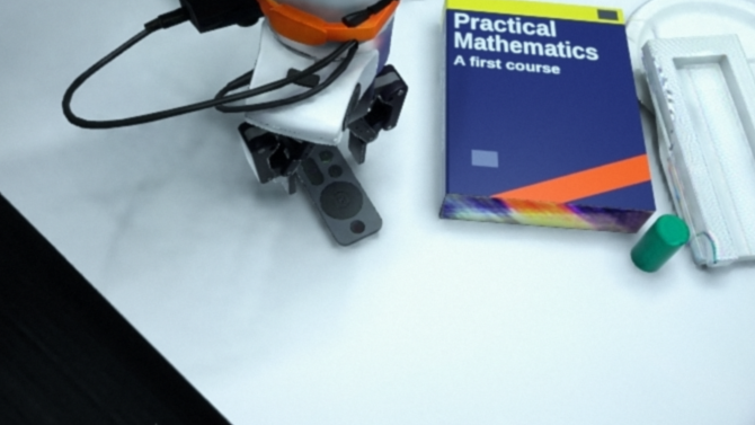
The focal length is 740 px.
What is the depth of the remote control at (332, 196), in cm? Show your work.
Real size ≈ 4.6 cm
Edge pixels: (316, 207), (358, 181)
Apparent size = √((358 − 316)² + (207 − 181)²) = 49 px
Depth = focal length × real size ÷ apparent size = 740 × 4.6 ÷ 49 = 69.5 cm
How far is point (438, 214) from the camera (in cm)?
66.6
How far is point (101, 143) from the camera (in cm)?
68.5
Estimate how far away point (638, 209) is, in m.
0.629
